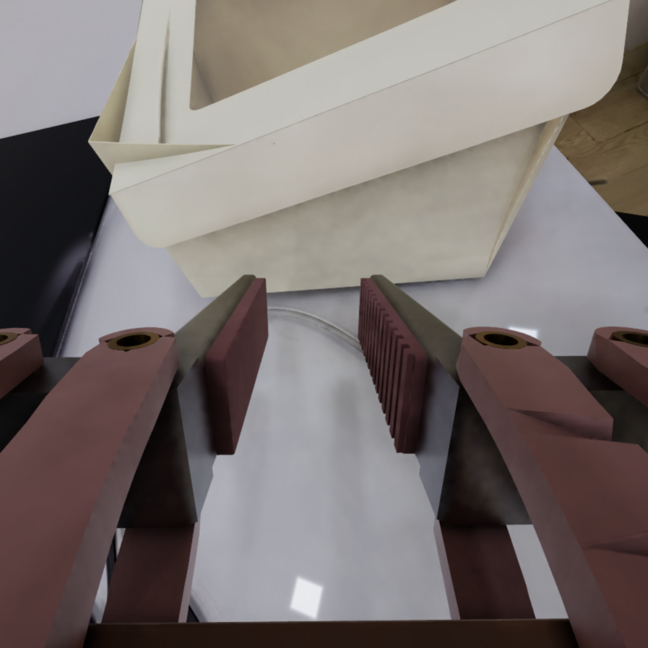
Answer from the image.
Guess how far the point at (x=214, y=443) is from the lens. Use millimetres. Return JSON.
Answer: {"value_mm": 60}
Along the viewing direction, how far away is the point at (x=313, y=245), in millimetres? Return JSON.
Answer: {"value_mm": 130}
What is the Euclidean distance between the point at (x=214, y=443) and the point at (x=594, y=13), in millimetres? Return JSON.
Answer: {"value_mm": 111}
